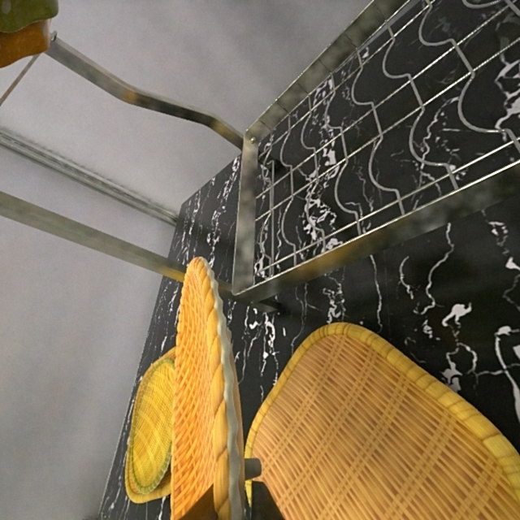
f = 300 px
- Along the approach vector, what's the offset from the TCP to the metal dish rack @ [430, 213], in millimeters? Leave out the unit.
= 122
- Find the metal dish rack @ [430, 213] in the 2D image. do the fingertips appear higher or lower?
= Lower
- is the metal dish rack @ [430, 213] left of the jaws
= Nope
